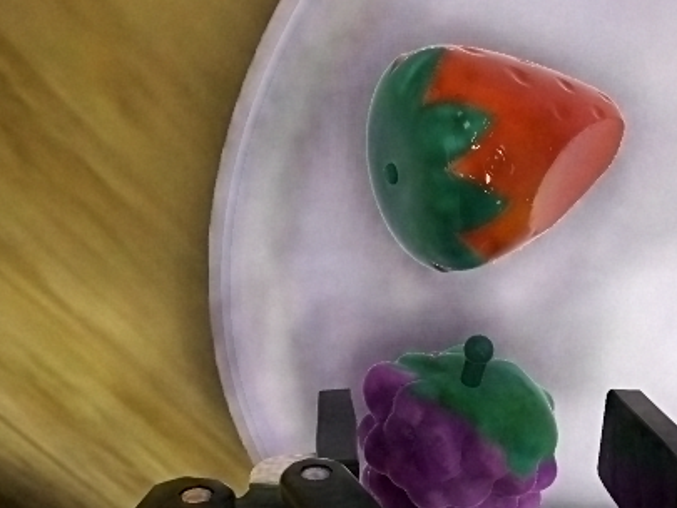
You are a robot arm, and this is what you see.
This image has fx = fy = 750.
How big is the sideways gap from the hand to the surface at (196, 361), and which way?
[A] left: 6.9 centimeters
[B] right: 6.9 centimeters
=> [A] left: 6.9 centimeters
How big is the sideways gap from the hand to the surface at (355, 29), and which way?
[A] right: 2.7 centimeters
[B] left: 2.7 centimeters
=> [B] left: 2.7 centimeters
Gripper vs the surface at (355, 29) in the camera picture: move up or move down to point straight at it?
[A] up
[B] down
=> [A] up
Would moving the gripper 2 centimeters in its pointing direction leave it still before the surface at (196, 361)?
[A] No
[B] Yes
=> [B] Yes
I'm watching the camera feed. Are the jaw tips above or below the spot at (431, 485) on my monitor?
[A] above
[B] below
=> [A] above
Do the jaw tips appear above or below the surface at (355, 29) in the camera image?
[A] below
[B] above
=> [A] below
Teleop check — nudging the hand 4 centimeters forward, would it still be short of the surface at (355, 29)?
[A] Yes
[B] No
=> [B] No
